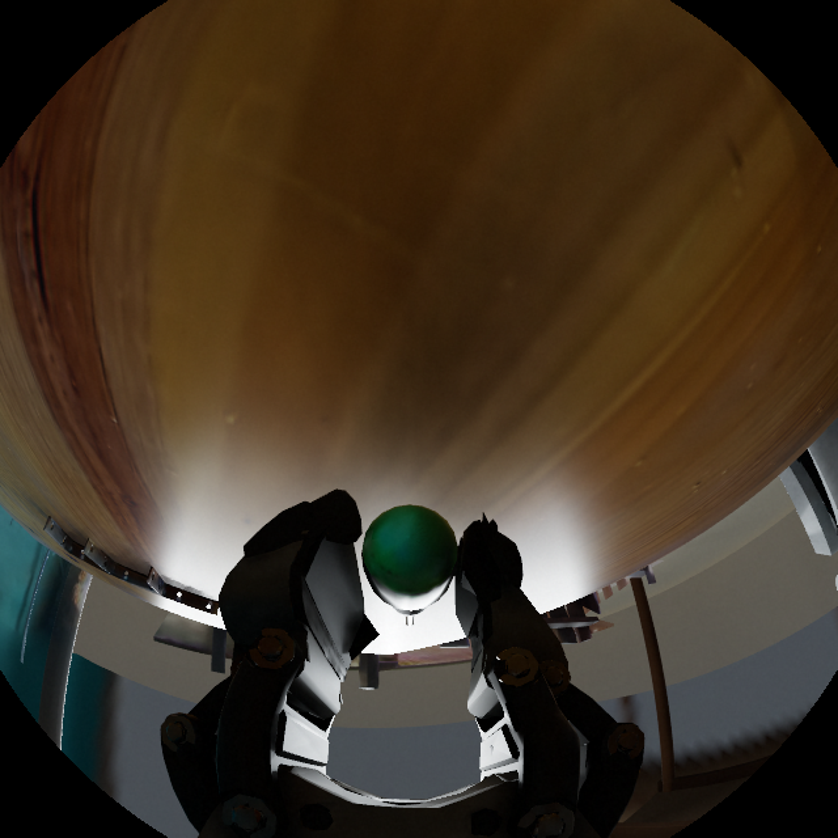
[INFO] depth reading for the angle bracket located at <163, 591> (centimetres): 22
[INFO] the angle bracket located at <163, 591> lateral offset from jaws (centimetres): 24 left
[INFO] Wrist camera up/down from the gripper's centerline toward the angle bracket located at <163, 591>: down
